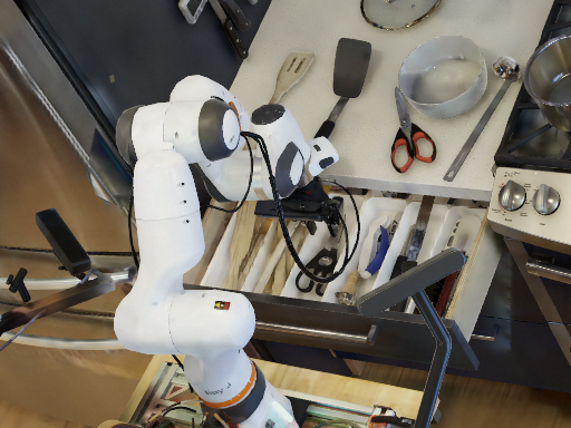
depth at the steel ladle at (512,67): 4.24 metres
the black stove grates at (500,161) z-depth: 4.13 metres
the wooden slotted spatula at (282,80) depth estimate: 4.51 metres
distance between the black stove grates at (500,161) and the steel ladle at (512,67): 0.22 metres
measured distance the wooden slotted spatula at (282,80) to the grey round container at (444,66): 0.35 metres
